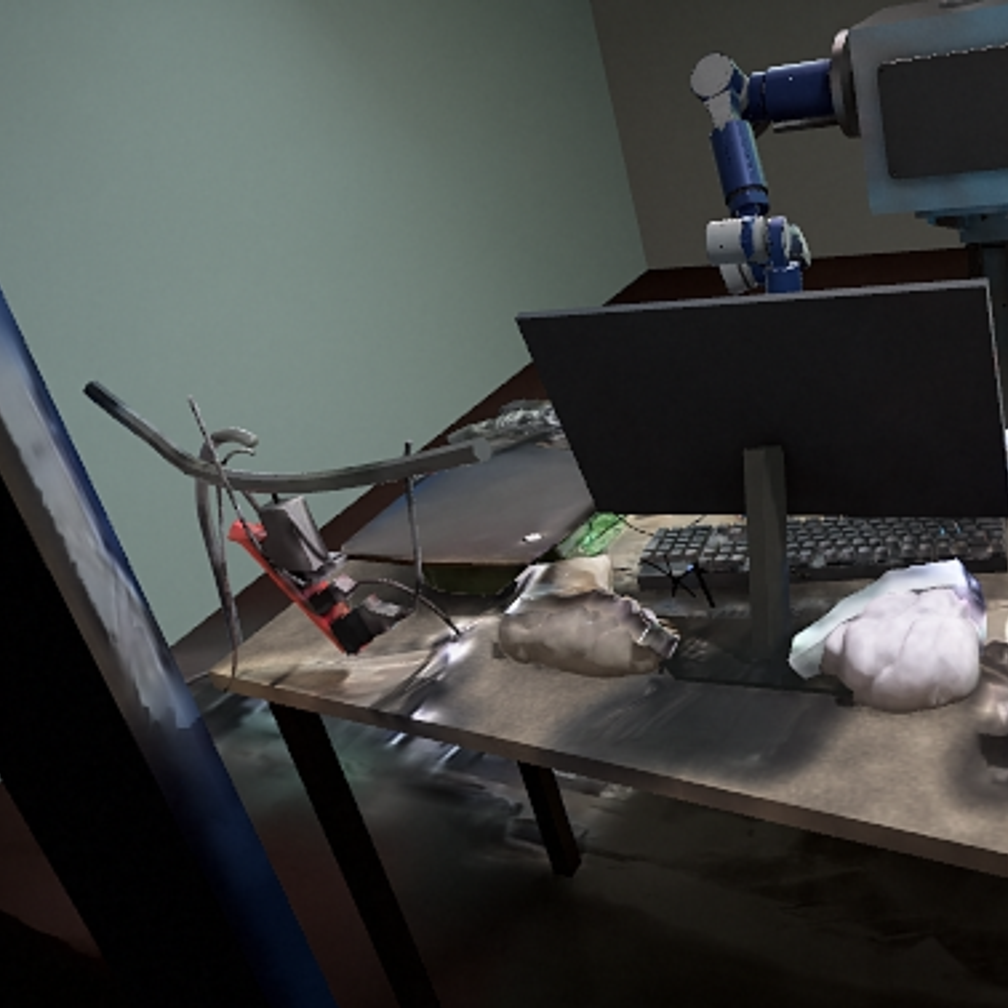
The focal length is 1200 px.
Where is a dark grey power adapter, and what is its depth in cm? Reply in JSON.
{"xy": [302, 542], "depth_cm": 131.9}
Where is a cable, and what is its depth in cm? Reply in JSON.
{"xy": [257, 481], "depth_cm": 128.2}
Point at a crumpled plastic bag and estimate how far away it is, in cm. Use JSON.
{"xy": [580, 612], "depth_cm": 137.3}
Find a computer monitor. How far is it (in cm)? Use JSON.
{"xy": [926, 377], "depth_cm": 116.6}
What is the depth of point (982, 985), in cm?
178.1
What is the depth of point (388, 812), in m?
2.44
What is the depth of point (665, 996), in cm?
188.8
